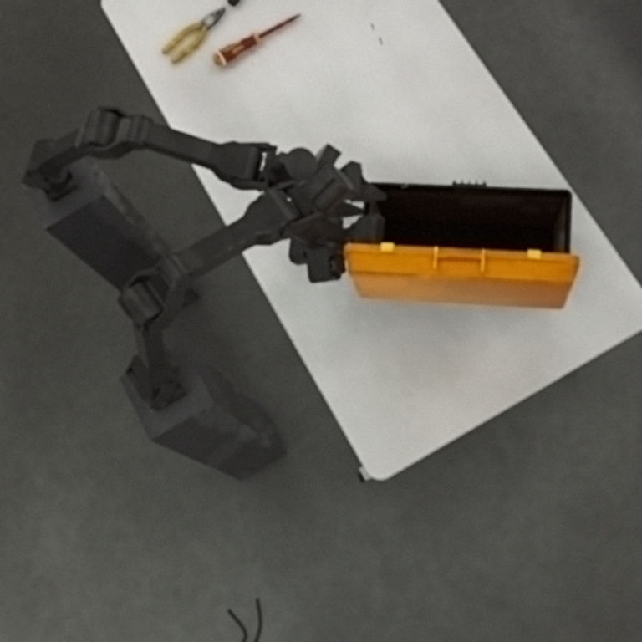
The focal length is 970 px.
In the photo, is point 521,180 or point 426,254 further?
point 521,180

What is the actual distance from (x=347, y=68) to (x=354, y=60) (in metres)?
0.022

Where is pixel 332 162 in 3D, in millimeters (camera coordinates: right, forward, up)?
(20, 1721, 280)

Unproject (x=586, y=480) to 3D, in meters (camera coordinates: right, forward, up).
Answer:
(0.662, 2.426, -0.397)

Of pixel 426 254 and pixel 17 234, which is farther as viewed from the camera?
pixel 17 234

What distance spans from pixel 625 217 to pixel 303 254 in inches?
48.86

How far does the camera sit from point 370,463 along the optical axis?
5.776 ft

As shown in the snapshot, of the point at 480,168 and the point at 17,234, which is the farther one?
the point at 17,234

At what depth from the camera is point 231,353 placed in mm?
2646

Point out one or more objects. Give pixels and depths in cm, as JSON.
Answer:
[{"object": "toolbox", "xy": [477, 262], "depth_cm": 149.0}]

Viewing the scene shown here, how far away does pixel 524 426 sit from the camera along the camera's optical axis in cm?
248.1

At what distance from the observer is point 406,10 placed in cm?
198.6

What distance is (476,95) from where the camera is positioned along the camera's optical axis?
1.915 meters

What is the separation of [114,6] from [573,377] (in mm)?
1424

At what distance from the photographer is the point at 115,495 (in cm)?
259.4

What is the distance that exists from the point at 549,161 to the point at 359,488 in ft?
3.395

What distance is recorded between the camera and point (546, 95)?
2.698 m

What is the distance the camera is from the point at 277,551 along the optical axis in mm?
2495
